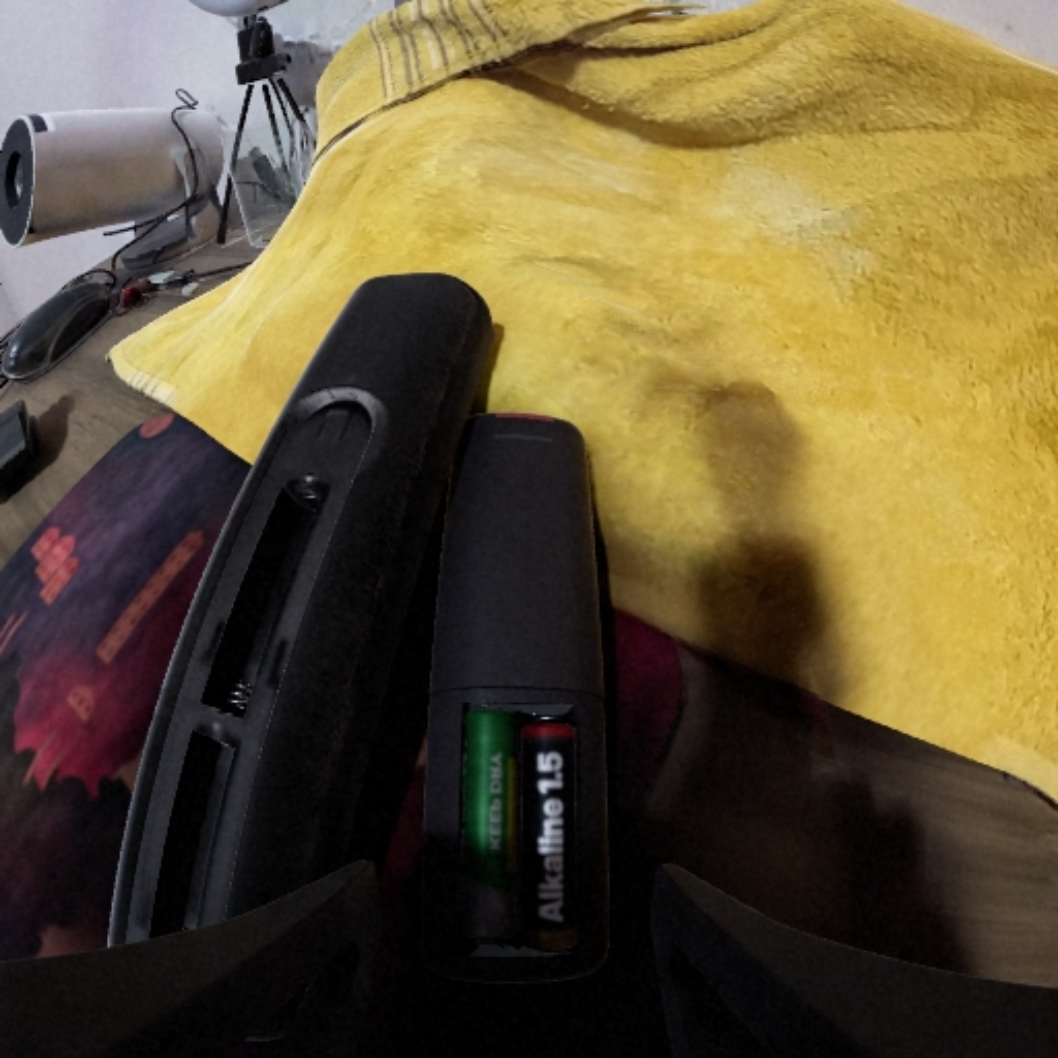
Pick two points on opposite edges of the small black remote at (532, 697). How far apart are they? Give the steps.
Real span ≈ 3.5 cm
Edges: (429, 697), (605, 697)
Apparent span = 605 − 429 = 176 px
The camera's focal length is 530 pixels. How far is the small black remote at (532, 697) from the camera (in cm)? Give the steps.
Distance = focal length × real span / apparent span = 530 × 3.5 / 176 = 10.5 cm
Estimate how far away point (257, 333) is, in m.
0.173
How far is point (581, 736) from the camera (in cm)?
9.2
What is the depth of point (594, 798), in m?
0.088
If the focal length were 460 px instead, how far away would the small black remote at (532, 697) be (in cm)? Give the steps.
Distance = focal length × real span / apparent span = 460 × 3.5 / 176 = 9.1 cm
